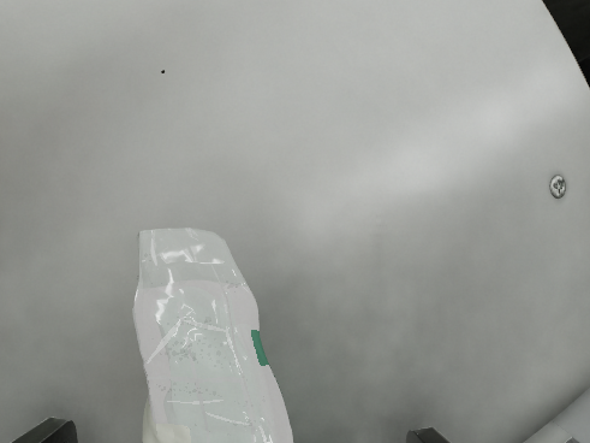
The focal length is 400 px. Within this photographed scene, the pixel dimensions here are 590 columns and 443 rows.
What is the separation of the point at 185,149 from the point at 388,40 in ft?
0.20

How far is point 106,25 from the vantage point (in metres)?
0.09

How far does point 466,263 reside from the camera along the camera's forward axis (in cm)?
10.1

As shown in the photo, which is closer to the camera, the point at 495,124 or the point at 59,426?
the point at 59,426

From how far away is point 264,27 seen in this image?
0.09 meters

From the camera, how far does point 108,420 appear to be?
95 millimetres

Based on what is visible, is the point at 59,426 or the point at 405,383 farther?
the point at 405,383

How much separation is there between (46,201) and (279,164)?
62mm

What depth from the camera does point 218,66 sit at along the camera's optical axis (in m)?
0.09

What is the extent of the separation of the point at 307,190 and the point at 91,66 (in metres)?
0.07

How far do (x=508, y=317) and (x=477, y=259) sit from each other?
22 millimetres

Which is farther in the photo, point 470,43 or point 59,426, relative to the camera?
point 470,43

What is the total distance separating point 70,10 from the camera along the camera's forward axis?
3.46 inches

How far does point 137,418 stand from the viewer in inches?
3.75

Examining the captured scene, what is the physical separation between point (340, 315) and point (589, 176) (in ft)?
0.30

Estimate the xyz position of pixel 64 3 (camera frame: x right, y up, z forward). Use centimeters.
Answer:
(-6.5, 6.2, 8.7)

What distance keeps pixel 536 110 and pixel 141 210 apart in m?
0.12

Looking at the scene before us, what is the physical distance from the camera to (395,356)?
10.0 centimetres

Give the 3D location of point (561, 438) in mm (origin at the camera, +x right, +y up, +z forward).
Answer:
(88, -71, 97)

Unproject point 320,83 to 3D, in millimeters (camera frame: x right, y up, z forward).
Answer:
(7, 34, 95)

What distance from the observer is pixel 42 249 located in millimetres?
91
